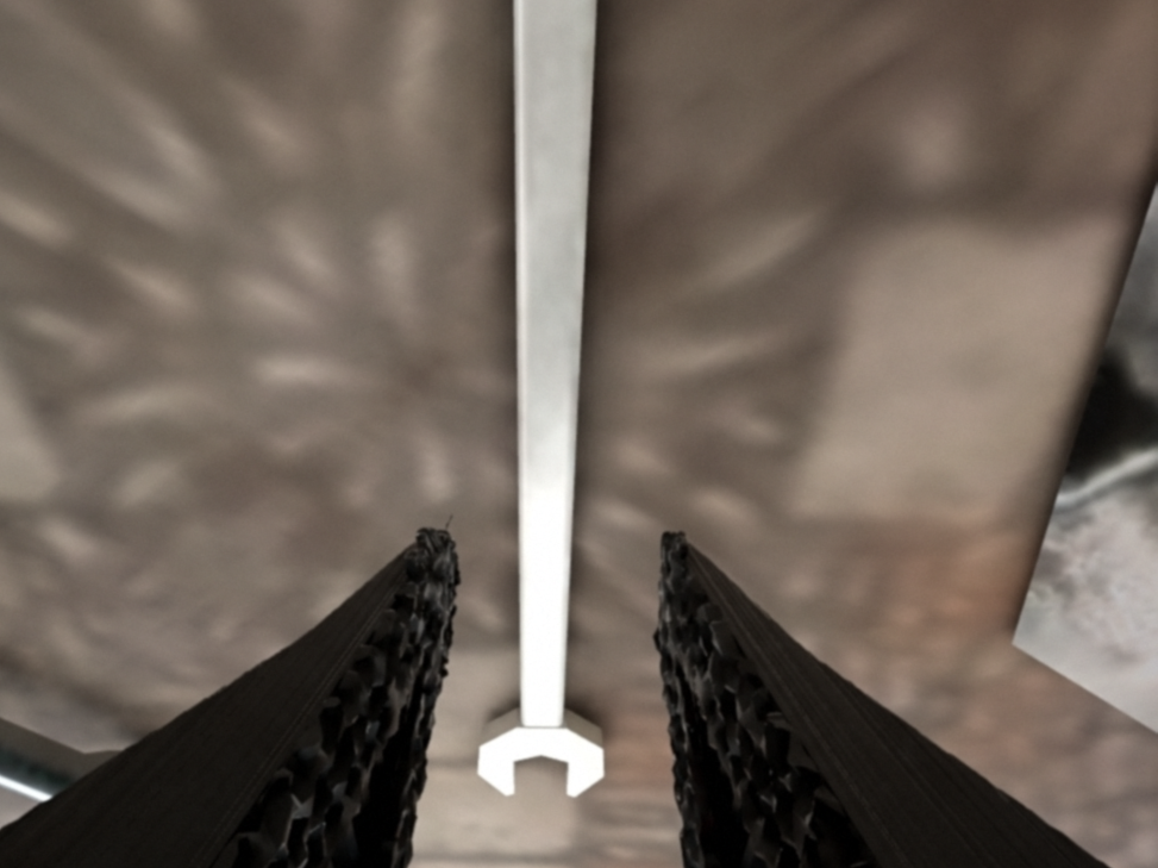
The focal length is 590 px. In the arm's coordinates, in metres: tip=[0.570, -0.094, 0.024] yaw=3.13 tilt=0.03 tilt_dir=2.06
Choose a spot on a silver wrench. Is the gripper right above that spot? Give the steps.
Silver wrench: pixel (557, 174)
Going straight down, the gripper lands at: (555, 515)
Error right in the picture ≈ -0.001 m
Error up in the picture ≈ 0.060 m
Picture right, in the arm's axes = (cos(yaw), sin(yaw)) = (cos(3.13), sin(3.13)) = (-1.000, 0.012)
Picture up, in the arm's axes = (-sin(yaw), cos(yaw)) = (-0.012, -1.000)
Move = error right × picture right + error up × picture up = -0.001 × (-1.000, 0.012) + 0.060 × (-0.012, -1.000) = (0.000, -0.060) m
New position = tip + move = (0.570, -0.094) + (0.000, -0.060) = (0.570, -0.154) m
Distance to move = √(0.000² + (-0.060)²) = 0.060 m
Lined up (within 0.02 m)? 0.060 ≥ 0.02, so no
